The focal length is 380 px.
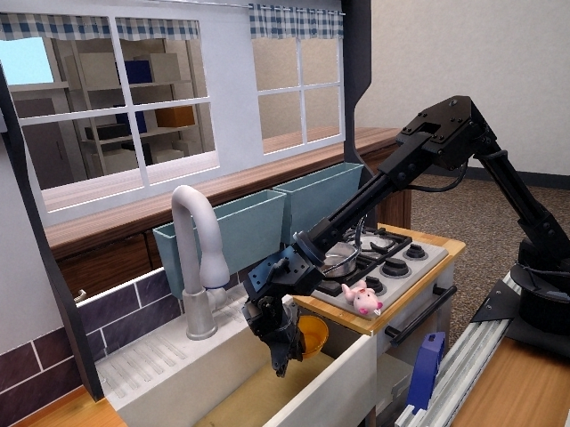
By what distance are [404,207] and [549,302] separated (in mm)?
1003

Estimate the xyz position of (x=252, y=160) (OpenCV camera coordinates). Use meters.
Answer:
(-0.060, -0.098, 0.711)

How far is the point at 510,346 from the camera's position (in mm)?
525

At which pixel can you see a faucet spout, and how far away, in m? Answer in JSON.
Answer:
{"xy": [186, 194], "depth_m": 0.474}

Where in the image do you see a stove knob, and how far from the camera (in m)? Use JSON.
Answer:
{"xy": [396, 269], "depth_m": 0.697}

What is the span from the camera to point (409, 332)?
2.160 ft

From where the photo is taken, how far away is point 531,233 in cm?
48.7

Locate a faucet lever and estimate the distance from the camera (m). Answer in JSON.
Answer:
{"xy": [219, 296], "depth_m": 0.609}

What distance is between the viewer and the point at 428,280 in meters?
0.705

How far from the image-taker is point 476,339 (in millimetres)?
515

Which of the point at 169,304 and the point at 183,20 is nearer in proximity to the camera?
the point at 183,20

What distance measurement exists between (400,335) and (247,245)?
305mm

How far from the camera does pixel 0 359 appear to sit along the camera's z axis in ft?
1.461

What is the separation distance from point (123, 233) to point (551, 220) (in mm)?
656

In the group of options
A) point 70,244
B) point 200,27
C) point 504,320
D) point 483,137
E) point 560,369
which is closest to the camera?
point 483,137

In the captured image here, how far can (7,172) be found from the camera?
0.419 meters

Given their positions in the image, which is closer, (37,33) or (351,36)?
(37,33)

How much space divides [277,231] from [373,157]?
0.639m

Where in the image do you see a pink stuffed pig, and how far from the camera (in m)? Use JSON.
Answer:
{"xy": [367, 307], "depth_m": 0.583}

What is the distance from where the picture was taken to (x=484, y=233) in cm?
211.2

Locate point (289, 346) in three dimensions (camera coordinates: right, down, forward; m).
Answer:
(0.005, 0.176, 0.507)
